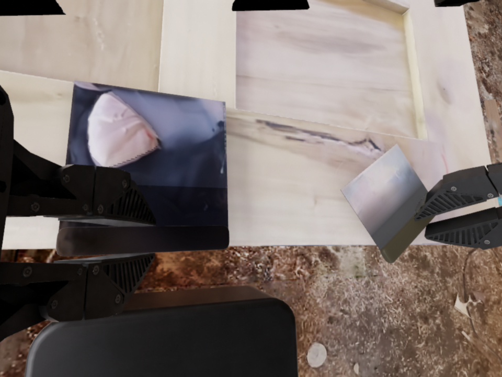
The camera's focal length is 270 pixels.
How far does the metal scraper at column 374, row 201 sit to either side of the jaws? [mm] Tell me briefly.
217mm to the right, roughly.
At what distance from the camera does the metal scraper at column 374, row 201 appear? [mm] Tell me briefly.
Around 298mm.
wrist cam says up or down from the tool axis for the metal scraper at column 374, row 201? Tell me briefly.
Up, as the camera sees it.
